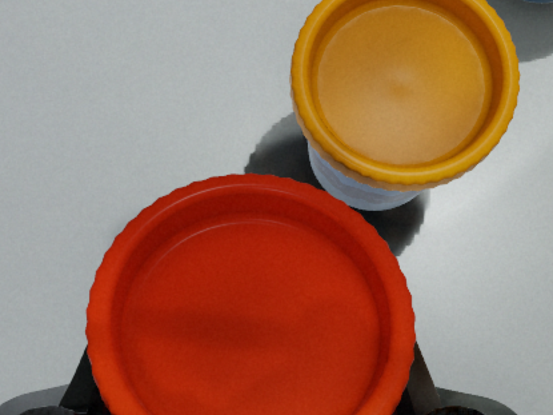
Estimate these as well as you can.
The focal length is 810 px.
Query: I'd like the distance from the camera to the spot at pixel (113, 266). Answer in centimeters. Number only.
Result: 12.8
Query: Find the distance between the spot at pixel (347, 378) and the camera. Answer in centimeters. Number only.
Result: 12.7
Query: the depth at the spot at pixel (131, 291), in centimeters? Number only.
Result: 13.3
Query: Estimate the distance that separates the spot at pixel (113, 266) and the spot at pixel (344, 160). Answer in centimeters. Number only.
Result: 6.5
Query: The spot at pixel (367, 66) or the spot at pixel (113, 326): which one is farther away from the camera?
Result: spot at pixel (367, 66)
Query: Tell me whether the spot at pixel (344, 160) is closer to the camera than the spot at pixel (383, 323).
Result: no
